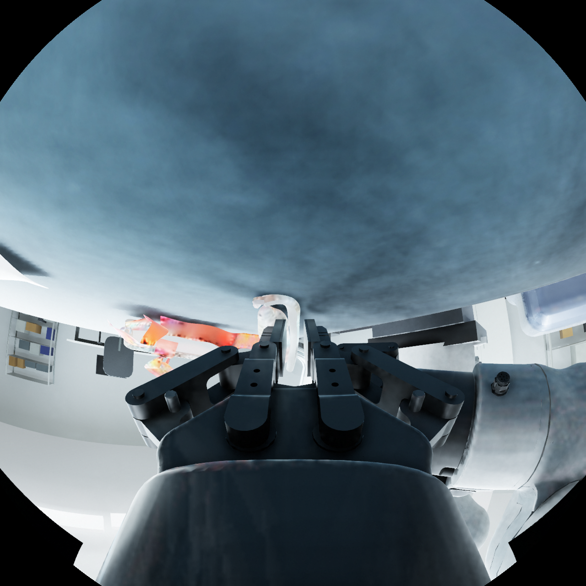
From the camera, how far is the surface at x=462, y=396 in cm? Reply in plain English.
It's 6.8 cm away.

How much farther into the scene does the orange lanyard at pixel x=198, y=335 lie than the curved whitish strip at pixel x=292, y=306 in cm? Reply in plain English.
About 8.4 cm.

What is the distance between the camera and the surface at x=391, y=338 in cm? Reply in plain English.
Estimated at 33.3 cm.

What distance is the surface at x=467, y=265 from the camera at in cm? Reply in plain English.
The depth is 9.0 cm.

